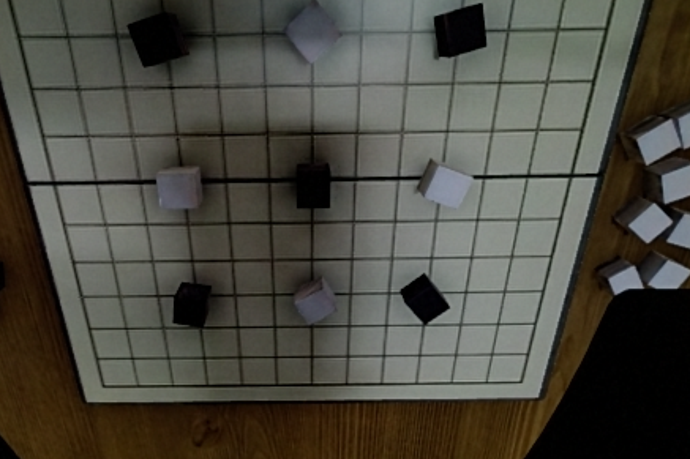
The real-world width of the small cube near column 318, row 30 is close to 1.1 cm.
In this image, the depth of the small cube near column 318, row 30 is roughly 12.4 cm.
